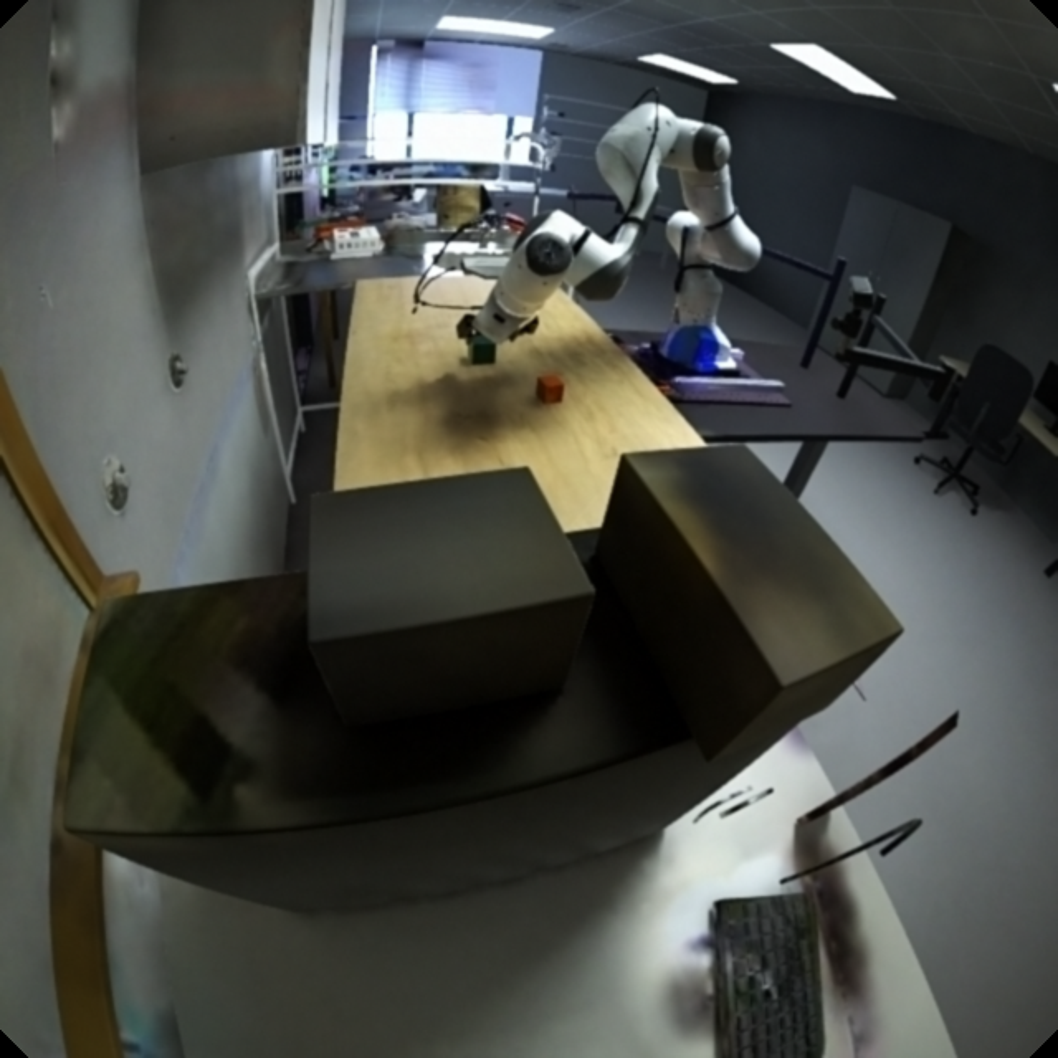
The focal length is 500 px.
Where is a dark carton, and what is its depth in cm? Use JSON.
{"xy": [483, 567], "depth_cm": 19.0}
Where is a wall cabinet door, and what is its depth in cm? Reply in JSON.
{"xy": [308, 58], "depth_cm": 49.2}
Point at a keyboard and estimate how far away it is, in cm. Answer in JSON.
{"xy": [759, 1020], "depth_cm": 32.1}
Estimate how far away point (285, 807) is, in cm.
17.4
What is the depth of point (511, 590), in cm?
18.3
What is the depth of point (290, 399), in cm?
218.6
